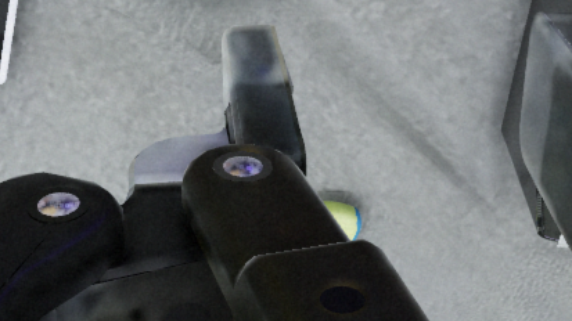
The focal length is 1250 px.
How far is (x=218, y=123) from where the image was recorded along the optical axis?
549mm

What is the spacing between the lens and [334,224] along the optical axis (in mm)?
115

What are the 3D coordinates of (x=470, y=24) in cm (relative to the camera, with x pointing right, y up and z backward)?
(7.8, 5.8, -53.7)

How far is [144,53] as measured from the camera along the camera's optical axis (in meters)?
0.519

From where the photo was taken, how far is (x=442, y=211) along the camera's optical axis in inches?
23.71

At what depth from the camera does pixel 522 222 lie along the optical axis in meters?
0.617

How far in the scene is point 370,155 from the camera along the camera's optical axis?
574 mm

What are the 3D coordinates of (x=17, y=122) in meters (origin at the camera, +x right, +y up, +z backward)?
(-0.115, 0.016, -0.529)

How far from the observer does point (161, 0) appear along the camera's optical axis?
50.6 cm

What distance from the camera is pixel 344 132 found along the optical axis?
0.562 metres

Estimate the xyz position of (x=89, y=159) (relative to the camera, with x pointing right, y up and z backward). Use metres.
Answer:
(-0.087, 0.000, -0.548)

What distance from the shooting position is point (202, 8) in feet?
1.678
